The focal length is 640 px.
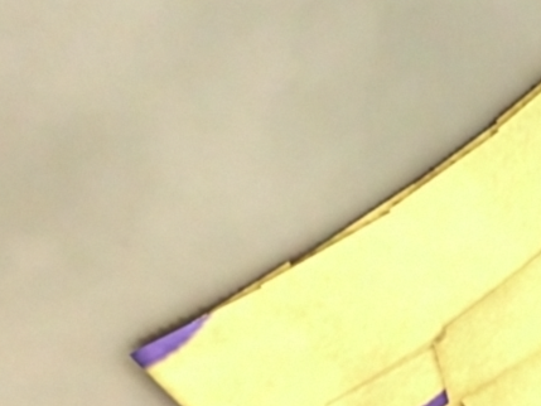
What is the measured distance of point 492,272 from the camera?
0.33 m

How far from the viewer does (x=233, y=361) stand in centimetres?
28.2

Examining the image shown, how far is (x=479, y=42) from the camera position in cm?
28.1

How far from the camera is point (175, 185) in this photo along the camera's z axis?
0.818ft

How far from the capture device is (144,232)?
0.824 ft

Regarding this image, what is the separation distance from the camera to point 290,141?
262mm

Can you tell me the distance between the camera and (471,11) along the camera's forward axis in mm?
273

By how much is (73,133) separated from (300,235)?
10.9 cm

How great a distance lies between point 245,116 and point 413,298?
12.9 centimetres

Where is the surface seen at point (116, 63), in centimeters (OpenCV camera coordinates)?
(-5.4, -5.1, 22.2)

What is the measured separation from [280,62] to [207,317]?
11.1 centimetres

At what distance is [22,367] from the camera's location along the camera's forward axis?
0.824 ft

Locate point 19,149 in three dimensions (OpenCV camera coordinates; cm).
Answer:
(-9.0, -2.1, 21.9)

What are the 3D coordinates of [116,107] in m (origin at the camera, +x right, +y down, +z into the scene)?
(-0.055, -0.036, 0.228)

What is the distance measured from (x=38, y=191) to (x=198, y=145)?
0.06 m

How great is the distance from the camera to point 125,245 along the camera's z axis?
25.0 cm
